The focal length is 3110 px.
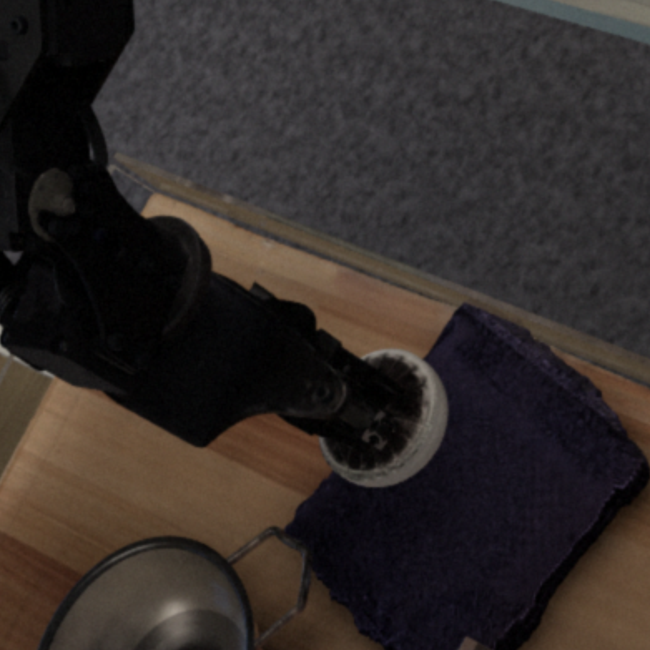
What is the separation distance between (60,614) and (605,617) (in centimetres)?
20.5

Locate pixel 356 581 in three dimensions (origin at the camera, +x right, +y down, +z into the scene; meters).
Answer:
(0.011, 0.085, 1.038)

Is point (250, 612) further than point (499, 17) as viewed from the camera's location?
No

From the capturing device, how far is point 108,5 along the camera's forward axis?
82.9cm

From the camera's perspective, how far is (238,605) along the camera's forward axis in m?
1.063

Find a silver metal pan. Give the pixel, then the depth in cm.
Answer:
(172, 635), 108.6 cm

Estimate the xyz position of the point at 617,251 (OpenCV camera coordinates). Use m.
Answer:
(0.171, -0.043, 1.816)

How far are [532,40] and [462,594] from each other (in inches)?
37.39

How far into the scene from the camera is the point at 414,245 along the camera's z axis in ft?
6.272

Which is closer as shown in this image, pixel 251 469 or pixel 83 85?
pixel 83 85

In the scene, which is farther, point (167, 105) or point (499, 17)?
point (167, 105)

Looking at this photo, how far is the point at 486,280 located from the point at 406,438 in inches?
35.31

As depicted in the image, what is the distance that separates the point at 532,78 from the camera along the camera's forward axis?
1.907m

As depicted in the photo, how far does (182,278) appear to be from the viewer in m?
0.894

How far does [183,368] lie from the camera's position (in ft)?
2.981

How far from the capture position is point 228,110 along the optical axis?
205.3 centimetres

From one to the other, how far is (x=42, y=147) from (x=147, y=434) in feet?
1.012

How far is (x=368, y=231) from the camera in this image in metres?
1.939
